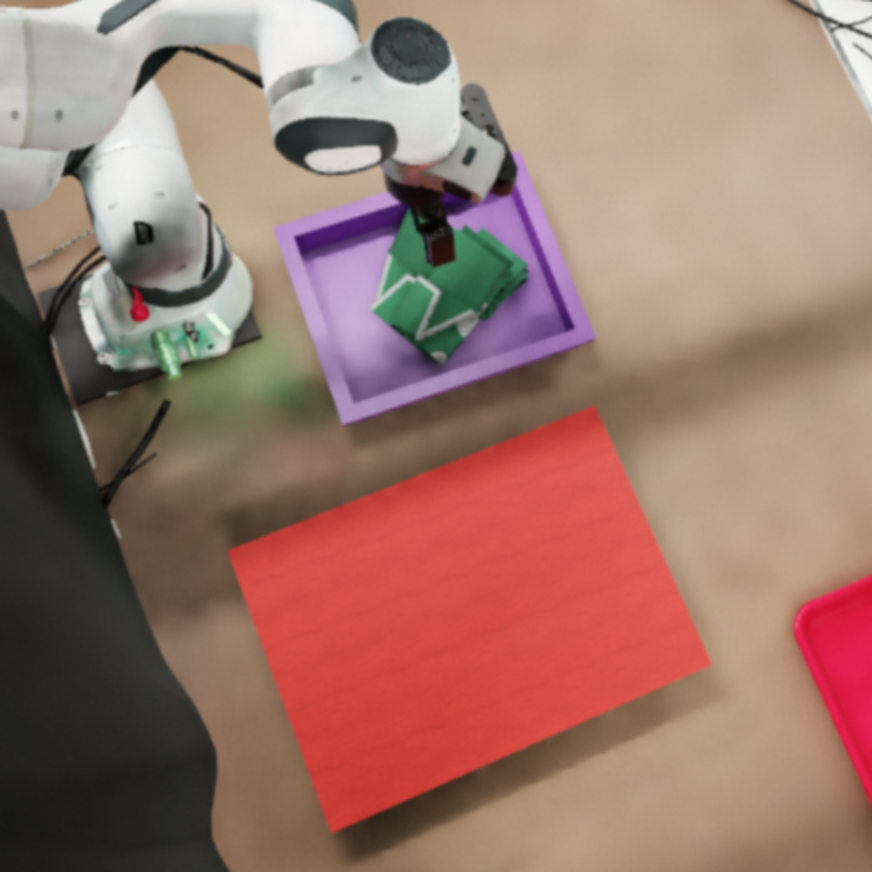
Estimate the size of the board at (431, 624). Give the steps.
True size ≈ 49.5 cm
Opposite edges: (279, 692), (649, 528)
Apparent size = sqrt((649 - 279)^2 + (692 - 528)^2) = 405 px
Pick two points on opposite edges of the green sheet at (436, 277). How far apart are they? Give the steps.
True size ≈ 16.8 cm
Opposite edges: (393, 242), (487, 318)
Apparent size = sqrt((487 - 393)^2 + (318 - 242)^2) = 121 px
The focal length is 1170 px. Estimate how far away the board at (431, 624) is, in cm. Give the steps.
Distance from the camera = focal length * true size / apparent size = 1170 * 49.5 / 405 = 143.0 cm
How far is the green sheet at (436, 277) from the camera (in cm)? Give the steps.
Distance from the camera = focal length * true size / apparent size = 1170 * 16.8 / 121 = 162.4 cm
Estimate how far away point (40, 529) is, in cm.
118.3
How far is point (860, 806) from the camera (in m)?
1.482
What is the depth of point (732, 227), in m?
1.676
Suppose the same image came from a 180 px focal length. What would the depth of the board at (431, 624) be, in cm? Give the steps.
Distance from the camera = focal length * true size / apparent size = 180 * 49.5 / 405 = 22.0 cm
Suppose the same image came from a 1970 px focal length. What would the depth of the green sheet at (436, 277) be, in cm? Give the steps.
Distance from the camera = focal length * true size / apparent size = 1970 * 16.8 / 121 = 273.5 cm
